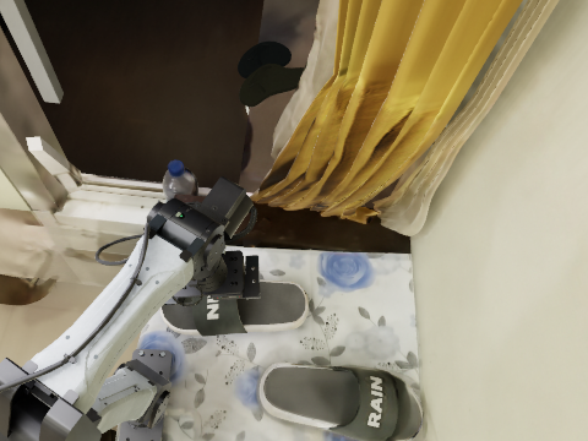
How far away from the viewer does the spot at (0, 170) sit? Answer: It's 102.0 centimeters away.
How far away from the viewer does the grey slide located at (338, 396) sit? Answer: The depth is 84.9 centimeters.
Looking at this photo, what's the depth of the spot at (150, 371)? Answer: The spot at (150, 371) sits about 71.3 centimeters away.
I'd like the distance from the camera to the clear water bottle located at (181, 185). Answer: That's 103.0 centimeters.
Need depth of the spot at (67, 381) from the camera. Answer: I'd say 41.2 centimeters.
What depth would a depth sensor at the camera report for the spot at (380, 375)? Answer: Somewhere near 83.8 centimeters.
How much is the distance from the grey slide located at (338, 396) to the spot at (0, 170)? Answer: It's about 86.1 centimeters.
